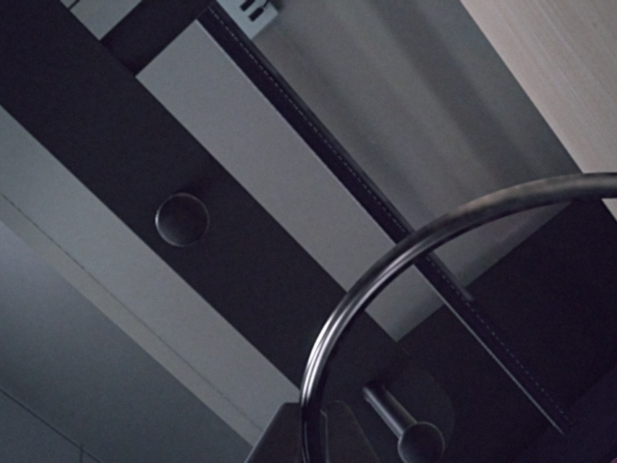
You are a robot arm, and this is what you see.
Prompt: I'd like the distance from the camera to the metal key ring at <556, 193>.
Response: approx. 93 mm

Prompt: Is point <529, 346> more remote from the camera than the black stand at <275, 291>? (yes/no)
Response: yes

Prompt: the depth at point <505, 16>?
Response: approx. 421 mm

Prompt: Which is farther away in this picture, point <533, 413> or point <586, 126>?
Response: point <533, 413>

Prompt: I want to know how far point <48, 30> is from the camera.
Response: approx. 157 mm

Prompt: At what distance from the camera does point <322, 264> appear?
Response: approx. 1584 mm

